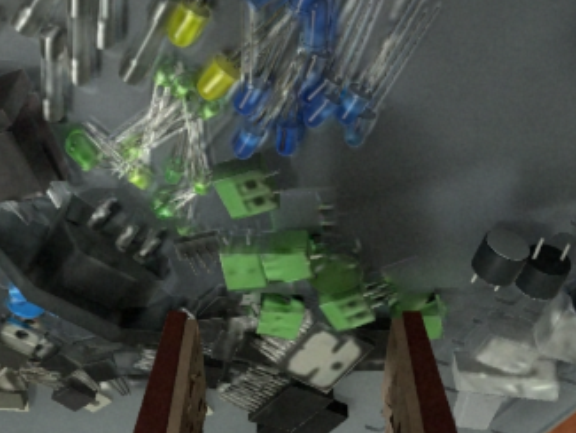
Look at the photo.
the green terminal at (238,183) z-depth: 0.155 m
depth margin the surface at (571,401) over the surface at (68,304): 0.062 m
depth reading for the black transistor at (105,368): 0.202 m
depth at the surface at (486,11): 0.136 m
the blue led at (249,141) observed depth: 0.150 m
